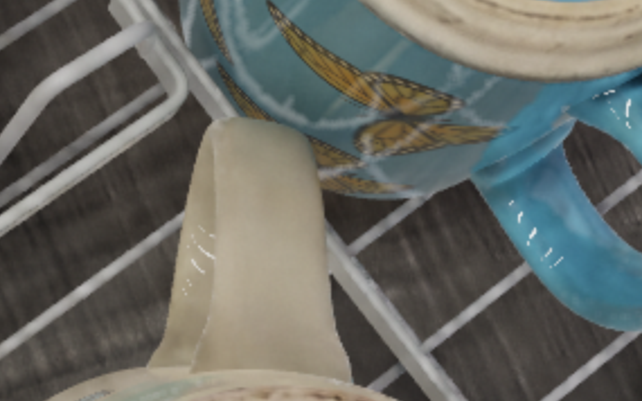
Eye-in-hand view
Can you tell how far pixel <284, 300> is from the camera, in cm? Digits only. 22.9
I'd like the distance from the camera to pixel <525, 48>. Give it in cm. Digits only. 22.7
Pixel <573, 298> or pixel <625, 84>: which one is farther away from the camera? pixel <573, 298>
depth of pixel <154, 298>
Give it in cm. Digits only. 37.0
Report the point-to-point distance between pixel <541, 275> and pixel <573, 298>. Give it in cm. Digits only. 1.0
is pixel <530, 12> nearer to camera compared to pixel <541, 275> yes
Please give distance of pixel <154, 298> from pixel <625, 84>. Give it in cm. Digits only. 15.5
